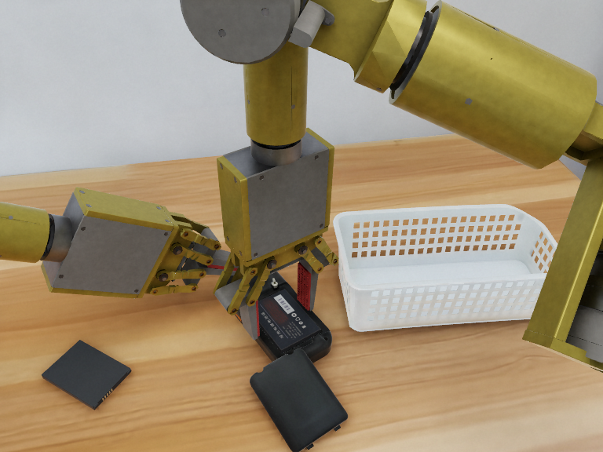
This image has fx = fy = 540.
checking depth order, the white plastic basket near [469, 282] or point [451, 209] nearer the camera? white plastic basket near [469, 282]
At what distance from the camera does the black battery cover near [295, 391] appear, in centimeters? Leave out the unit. 53.4
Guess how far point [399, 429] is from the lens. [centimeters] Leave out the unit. 52.8
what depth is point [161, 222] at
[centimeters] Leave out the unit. 51.8
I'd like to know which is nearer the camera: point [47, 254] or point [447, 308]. point [47, 254]
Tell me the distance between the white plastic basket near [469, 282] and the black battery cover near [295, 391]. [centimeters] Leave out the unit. 21.1
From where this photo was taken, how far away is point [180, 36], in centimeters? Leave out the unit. 75.3
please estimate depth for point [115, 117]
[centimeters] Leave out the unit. 80.8
